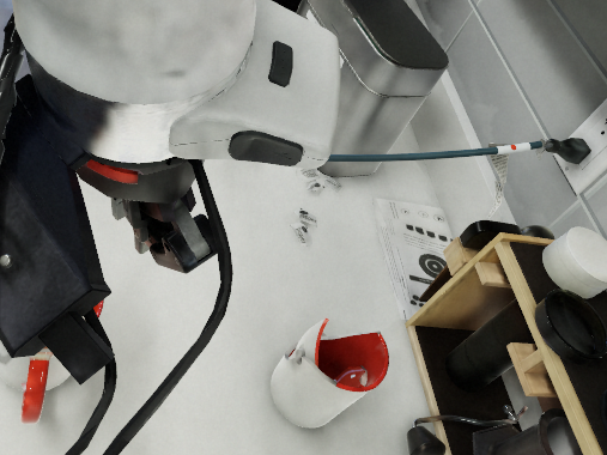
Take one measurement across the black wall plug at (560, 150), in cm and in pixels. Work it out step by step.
Actual size ≈ 6.1 cm
Edge pixels: (536, 150), (591, 150)
Size in the image = 591 - 536 = 55 px
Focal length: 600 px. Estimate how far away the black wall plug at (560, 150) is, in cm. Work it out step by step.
Depth = focal length × actual size / size in the image = 600 × 6.1 / 55 = 66.5 cm
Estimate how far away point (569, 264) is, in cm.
59.1
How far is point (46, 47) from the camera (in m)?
0.20
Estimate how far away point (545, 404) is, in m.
0.67
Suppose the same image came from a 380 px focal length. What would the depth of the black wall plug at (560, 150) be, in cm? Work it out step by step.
Depth = focal length × actual size / size in the image = 380 × 6.1 / 55 = 42.1 cm
